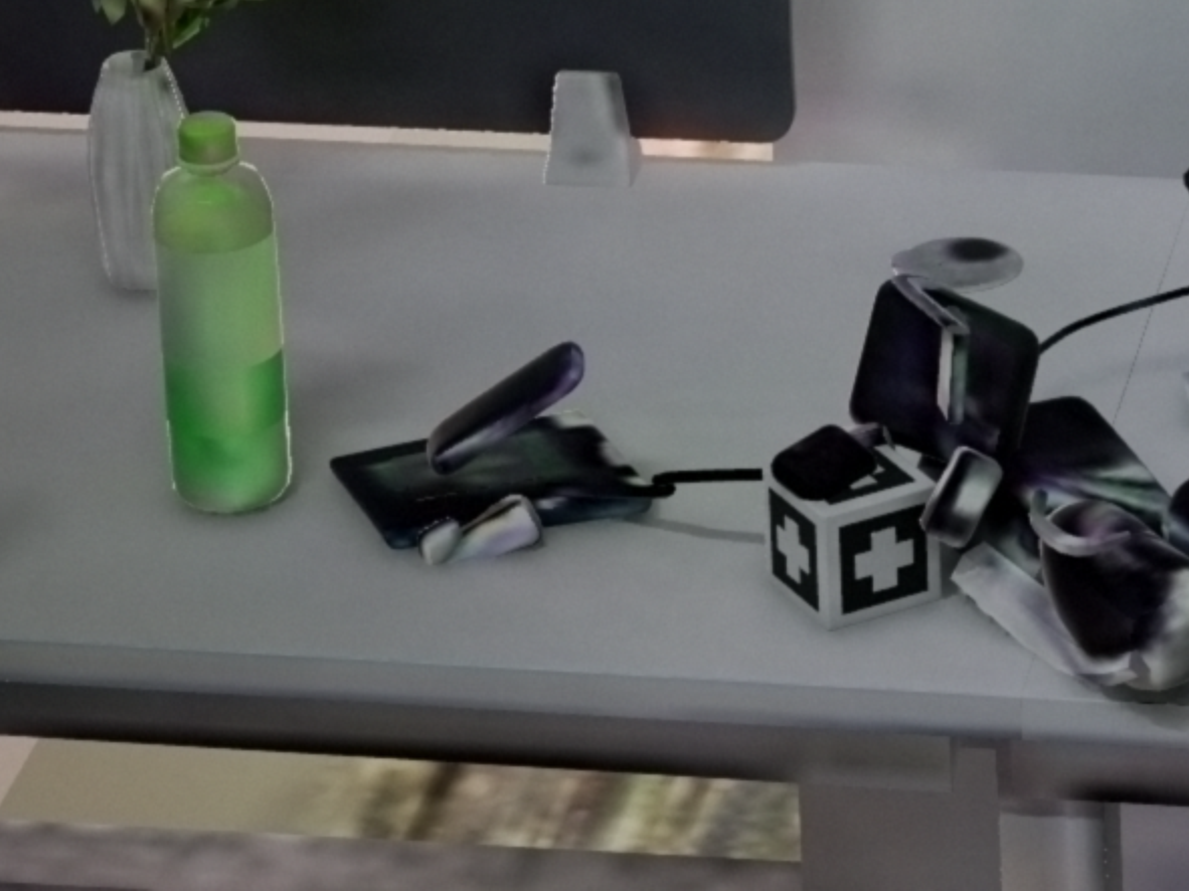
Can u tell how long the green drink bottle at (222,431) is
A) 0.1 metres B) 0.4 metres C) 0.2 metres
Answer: C
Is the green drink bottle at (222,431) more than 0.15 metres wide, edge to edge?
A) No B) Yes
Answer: A
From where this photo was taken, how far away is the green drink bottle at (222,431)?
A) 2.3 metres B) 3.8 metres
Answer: B
